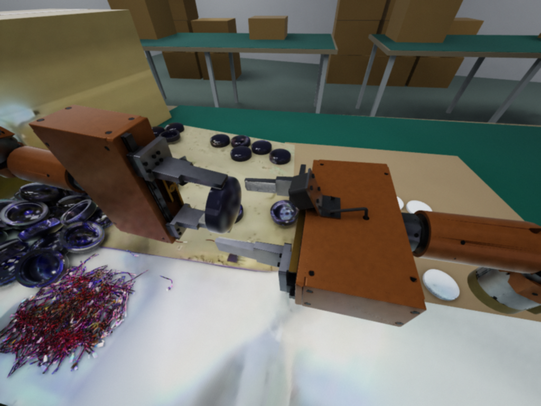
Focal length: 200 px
The actual distance between the round black disc at (218, 200) and the dark round disc at (46, 273) is close to 39.5 cm.
Relative to the camera, the round black disc at (218, 200) sits at a depth of 18.9 cm.
The z-distance from the camera to the dark round disc at (46, 273) is 34.9 cm.
The spot at (63, 91) is farther from the camera than the white disc at (431, 277) by 18.6 cm.
The distance between the lens and the spot at (50, 89) is 50.4 cm.
The depth of the spot at (449, 283) is 33.2 cm.
